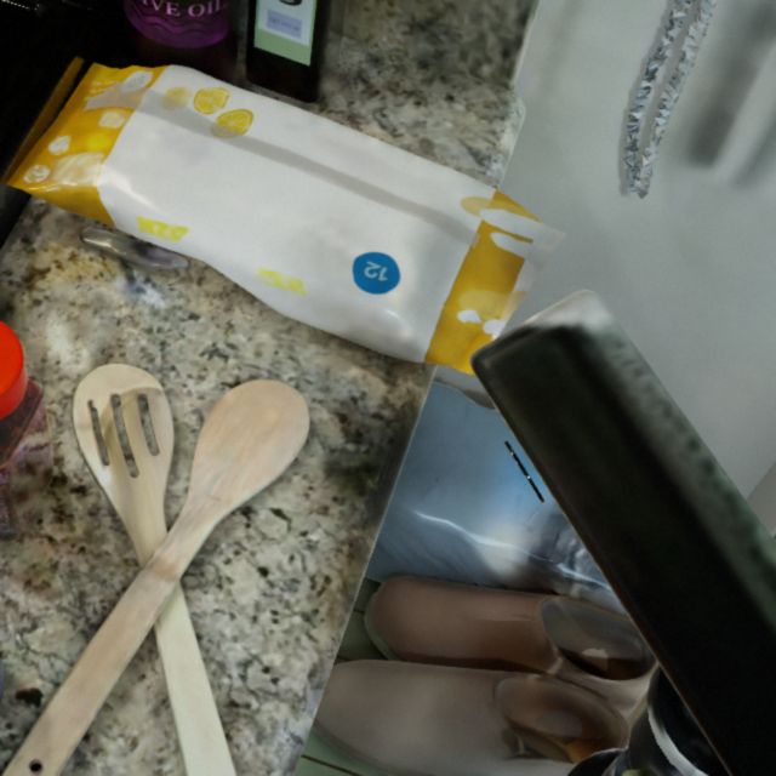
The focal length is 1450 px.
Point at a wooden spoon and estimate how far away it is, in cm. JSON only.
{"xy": [261, 450], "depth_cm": 86.5}
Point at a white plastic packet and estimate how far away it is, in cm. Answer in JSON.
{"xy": [463, 254], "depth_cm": 91.4}
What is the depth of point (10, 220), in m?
0.931
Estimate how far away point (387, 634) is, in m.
1.220
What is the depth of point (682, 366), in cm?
129.1
